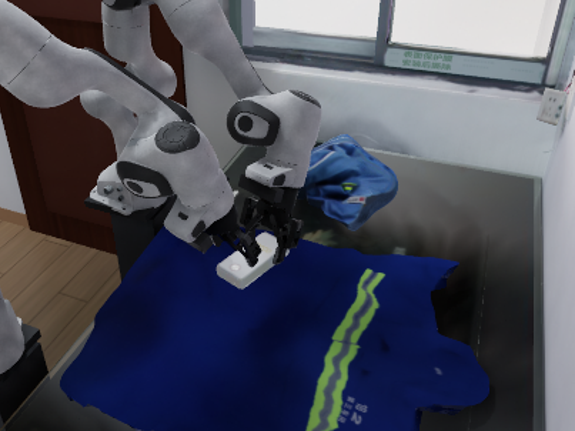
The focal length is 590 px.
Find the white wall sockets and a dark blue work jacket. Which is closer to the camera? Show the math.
White wall sockets: at (550, 104), depth: about 151.7 cm
Dark blue work jacket: at (293, 367), depth: about 113.3 cm
Compare the depths: 113.3 < 151.7
Closer: dark blue work jacket
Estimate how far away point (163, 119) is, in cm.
100.8
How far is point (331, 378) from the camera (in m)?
1.11
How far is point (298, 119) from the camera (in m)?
1.10
